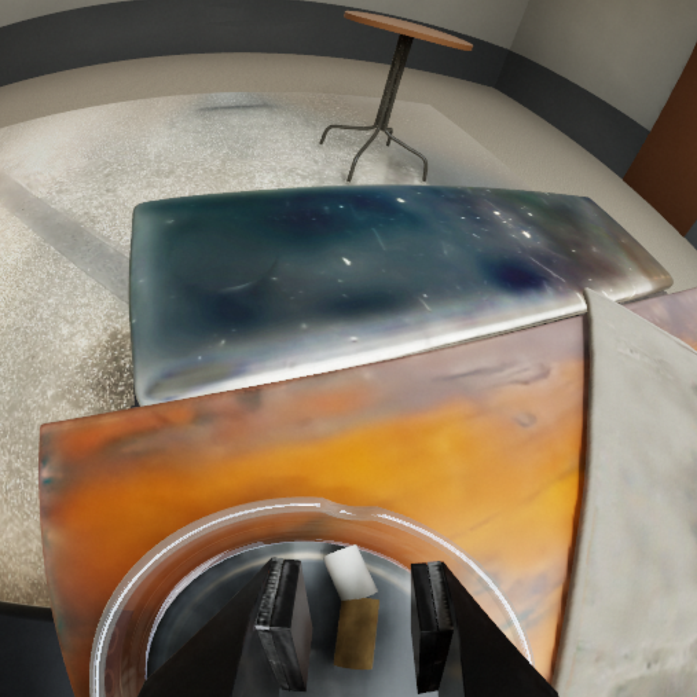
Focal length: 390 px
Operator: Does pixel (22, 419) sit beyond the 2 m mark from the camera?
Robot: Nope
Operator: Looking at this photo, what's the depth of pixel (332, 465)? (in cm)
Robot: 13.0 cm
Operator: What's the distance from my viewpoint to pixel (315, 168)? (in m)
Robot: 1.683 m
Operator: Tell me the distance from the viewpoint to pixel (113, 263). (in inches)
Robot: 43.7 in
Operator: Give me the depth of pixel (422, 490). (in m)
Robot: 0.130 m
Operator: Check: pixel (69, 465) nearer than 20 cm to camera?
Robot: Yep
